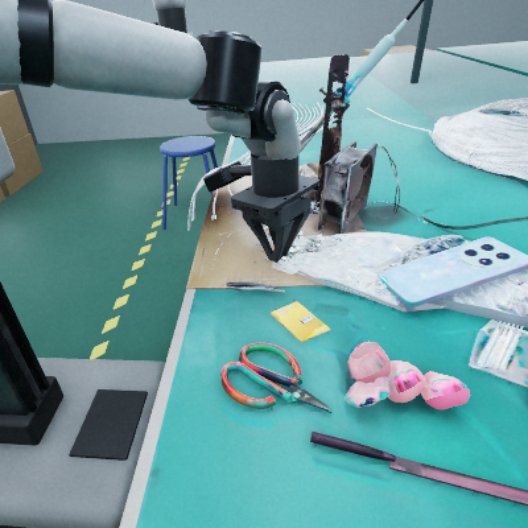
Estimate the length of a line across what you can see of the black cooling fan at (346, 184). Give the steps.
Physical size ≈ 15.3 cm
Opposite edges: (340, 233), (352, 142)
Apparent size = √((352 − 340)² + (233 − 142)²) = 92 px
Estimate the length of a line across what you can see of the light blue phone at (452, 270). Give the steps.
Physical size ≈ 16.8 cm
Opposite edges: (390, 291), (517, 249)
Apparent size = √((517 − 390)² + (291 − 249)²) = 134 px
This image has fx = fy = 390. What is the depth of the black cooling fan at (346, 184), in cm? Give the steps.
Distance = focal length × physical size ÷ apparent size = 390 × 15.3 ÷ 92 = 64.9 cm
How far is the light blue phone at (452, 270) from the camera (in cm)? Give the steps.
Distance = focal length × physical size ÷ apparent size = 390 × 16.8 ÷ 134 = 48.9 cm
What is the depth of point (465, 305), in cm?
45.2
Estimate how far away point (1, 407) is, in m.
0.96
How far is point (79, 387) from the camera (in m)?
1.13
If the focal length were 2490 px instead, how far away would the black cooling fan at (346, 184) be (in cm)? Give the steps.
Distance = focal length × physical size ÷ apparent size = 2490 × 15.3 ÷ 92 = 414.1 cm
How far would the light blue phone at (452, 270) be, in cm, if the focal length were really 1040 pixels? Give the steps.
Distance = focal length × physical size ÷ apparent size = 1040 × 16.8 ÷ 134 = 130.4 cm
